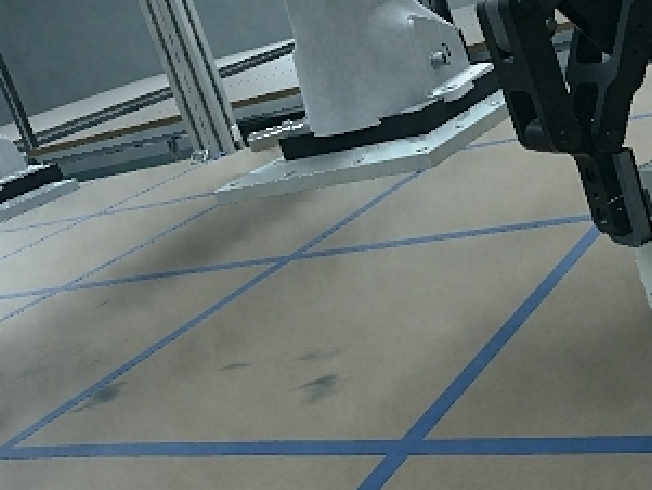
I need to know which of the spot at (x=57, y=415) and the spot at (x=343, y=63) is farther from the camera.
the spot at (x=343, y=63)
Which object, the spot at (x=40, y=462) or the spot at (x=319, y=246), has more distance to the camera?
the spot at (x=319, y=246)
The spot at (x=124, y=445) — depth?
47 centimetres
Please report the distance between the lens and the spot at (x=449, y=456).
35 centimetres
